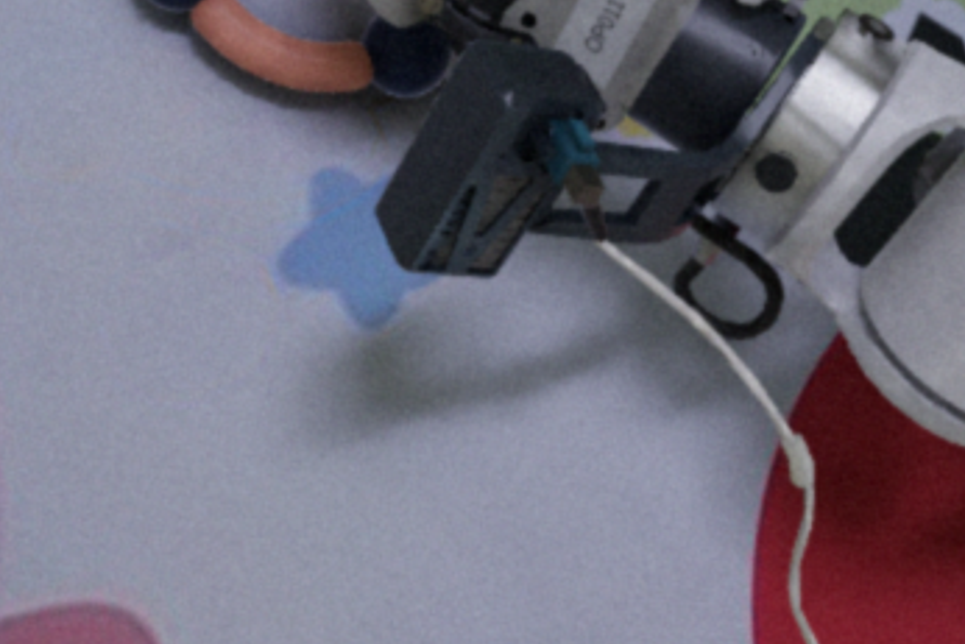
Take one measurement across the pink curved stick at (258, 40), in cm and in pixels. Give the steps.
True span ≈ 7.1 cm
Endpoints: (189, 14), (370, 83)
Span in pixels = √((370 − 189)² + (83 − 14)²) = 194 px
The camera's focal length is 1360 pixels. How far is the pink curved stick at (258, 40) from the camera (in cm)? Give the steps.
Depth = focal length × true span / span in pixels = 1360 × 7.1 / 194 = 49.8 cm
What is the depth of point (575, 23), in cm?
42.7
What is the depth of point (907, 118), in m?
0.392
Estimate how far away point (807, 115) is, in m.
0.396
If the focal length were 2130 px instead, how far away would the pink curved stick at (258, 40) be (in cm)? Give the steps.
Depth = focal length × true span / span in pixels = 2130 × 7.1 / 194 = 78.0 cm
